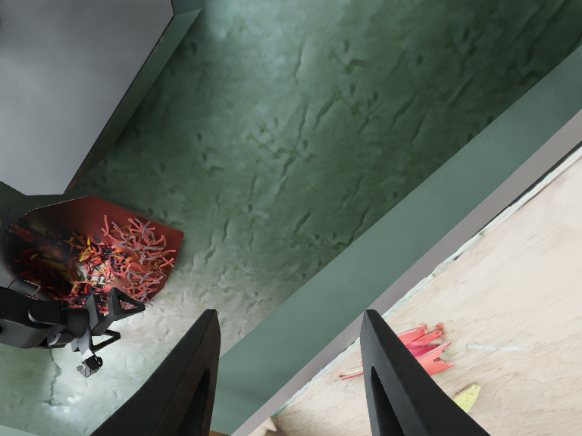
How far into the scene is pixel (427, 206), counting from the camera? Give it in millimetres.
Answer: 1079 mm.
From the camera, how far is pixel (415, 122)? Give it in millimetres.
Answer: 920 mm.
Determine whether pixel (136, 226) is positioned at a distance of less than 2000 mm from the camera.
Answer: Yes.
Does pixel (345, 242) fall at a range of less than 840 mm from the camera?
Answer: No.
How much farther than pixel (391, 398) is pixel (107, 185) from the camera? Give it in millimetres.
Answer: 968 mm.
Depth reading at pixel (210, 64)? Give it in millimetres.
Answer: 842 mm.
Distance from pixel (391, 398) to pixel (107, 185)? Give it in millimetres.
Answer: 1143 mm.
